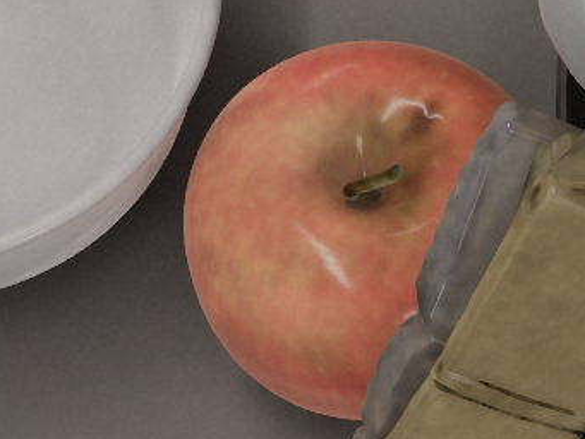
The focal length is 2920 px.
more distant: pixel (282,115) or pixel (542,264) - Pixel (282,115).
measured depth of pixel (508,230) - 0.50 meters.
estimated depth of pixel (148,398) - 0.64 meters.
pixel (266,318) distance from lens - 0.58 meters.
